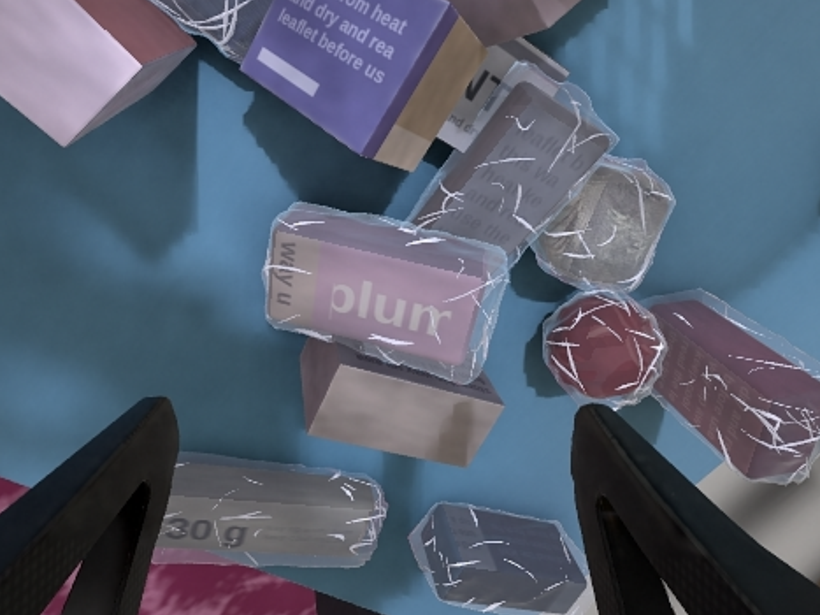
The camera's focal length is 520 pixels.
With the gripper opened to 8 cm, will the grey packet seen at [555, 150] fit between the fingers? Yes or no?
yes

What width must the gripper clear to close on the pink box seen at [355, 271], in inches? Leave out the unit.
1.6

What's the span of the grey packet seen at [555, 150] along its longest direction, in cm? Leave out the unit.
5.1

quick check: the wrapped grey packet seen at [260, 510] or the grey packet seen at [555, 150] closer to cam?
grey packet

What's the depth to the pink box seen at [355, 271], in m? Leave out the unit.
0.145

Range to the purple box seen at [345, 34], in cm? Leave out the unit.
11.5

